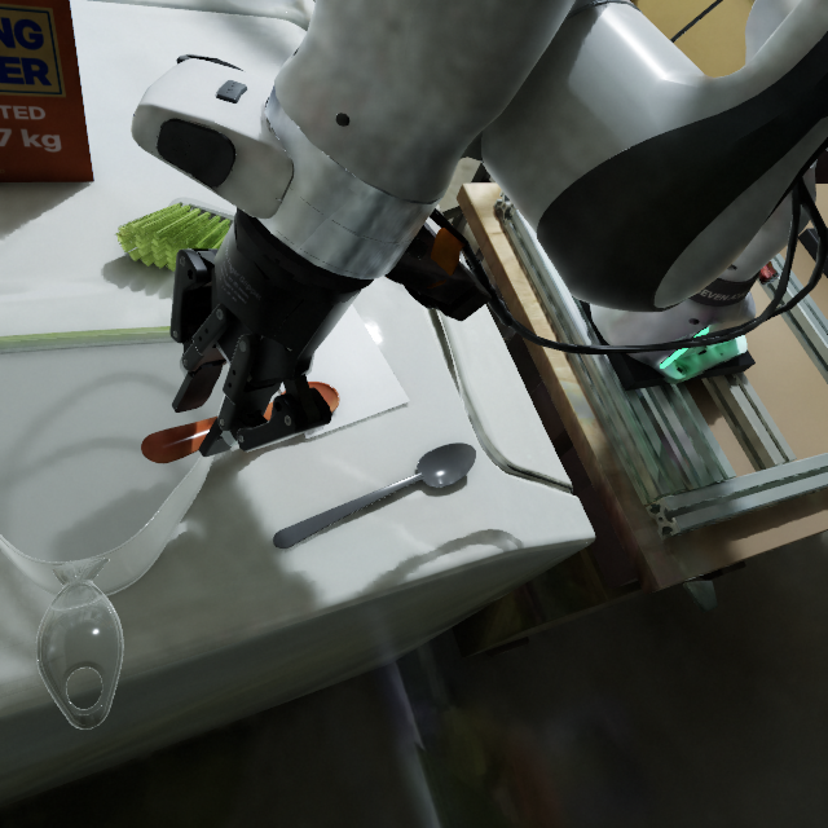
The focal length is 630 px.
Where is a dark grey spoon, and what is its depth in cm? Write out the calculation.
Position in the image: (432, 470)
Edges: (279, 548), (475, 450)
Size in the image = √((475 − 279)² + (548 − 450)²) = 219 px
Physical size ≈ 17.7 cm
Depth = focal length × physical size / size in the image = 630 × 17.7 / 219 = 50.9 cm
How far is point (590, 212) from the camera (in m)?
0.255
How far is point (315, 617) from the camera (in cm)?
44.8
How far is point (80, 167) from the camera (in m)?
0.543
